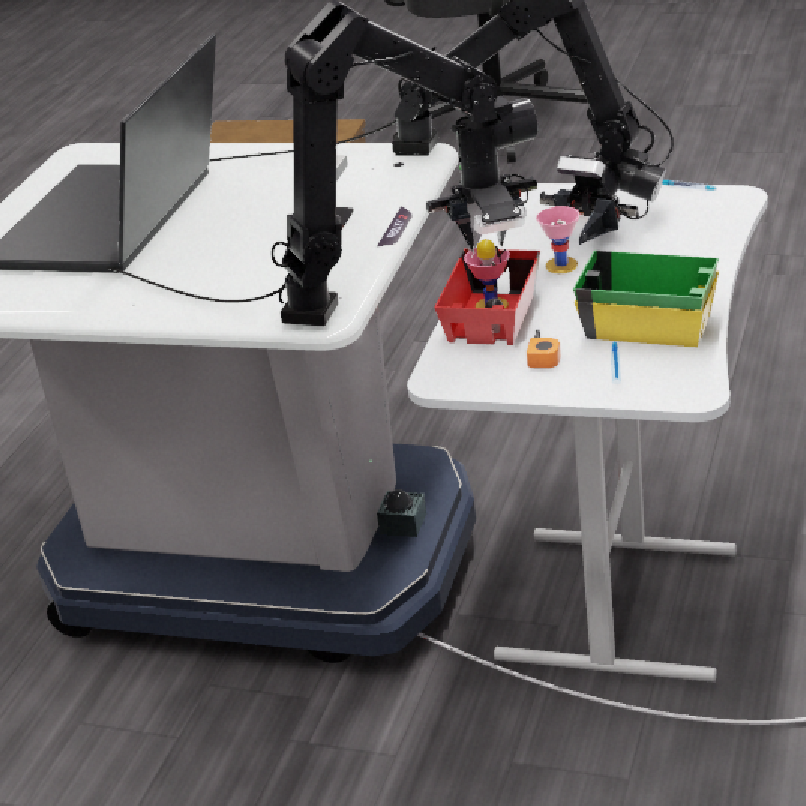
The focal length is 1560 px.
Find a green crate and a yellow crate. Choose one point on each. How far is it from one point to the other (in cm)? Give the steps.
Green crate: pixel (613, 270), depth ≈ 236.2 cm
Yellow crate: pixel (689, 320), depth ≈ 223.2 cm
Difference across the image ≈ 12.2 cm
Depth difference = 236.2 - 223.2 = 13.0 cm
Straight-line distance = sqrt(difference across the image^2 + depth difference^2) = sqrt(12.2^2 + 13.0^2) = 17.8 cm
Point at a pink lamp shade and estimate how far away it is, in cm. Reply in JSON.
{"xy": [571, 224], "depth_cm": 245.1}
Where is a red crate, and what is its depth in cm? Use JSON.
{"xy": [469, 290], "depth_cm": 246.0}
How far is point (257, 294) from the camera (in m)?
2.367
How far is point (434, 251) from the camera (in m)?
4.095
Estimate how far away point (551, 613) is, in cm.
280.9
